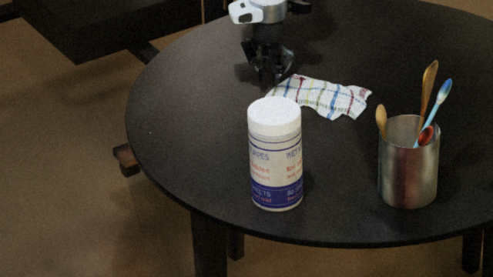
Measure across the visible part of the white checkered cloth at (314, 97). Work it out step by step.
Real span ≈ 22.7 cm
Endpoints: (272, 89), (365, 107)
Span in pixels = √((365 − 272)² + (107 − 89)²) = 95 px
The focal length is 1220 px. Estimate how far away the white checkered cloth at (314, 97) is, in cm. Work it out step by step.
Distance = focal length × real span ÷ span in pixels = 1220 × 22.7 ÷ 95 = 291.5 cm
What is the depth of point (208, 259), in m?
2.663
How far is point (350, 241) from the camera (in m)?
2.416
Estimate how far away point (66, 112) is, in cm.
427.2
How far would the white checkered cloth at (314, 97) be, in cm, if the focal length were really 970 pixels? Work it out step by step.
Distance = focal length × real span ÷ span in pixels = 970 × 22.7 ÷ 95 = 231.8 cm
